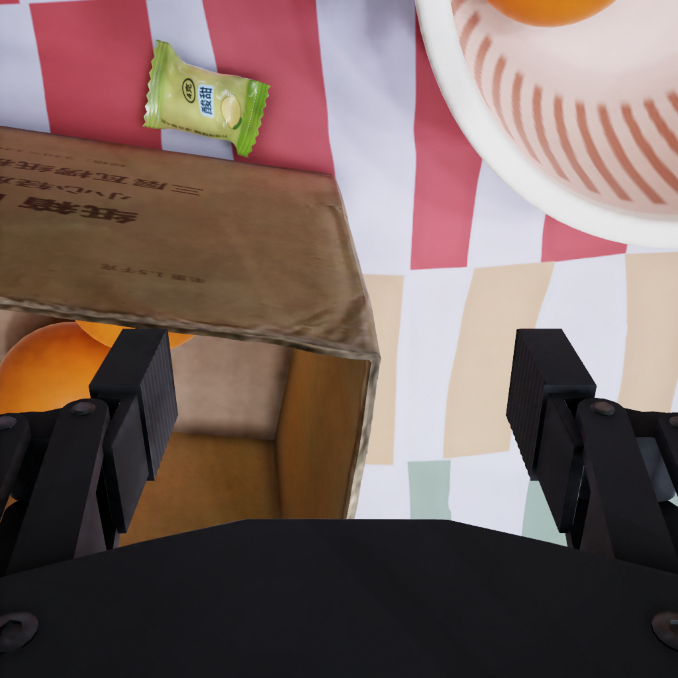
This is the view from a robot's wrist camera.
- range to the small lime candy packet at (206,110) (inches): 11
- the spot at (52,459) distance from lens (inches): 4
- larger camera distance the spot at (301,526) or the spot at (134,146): spot at (134,146)
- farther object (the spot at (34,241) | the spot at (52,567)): spot at (34,241)
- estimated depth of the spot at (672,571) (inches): 3
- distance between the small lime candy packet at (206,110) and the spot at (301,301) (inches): 5
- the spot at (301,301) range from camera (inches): 7
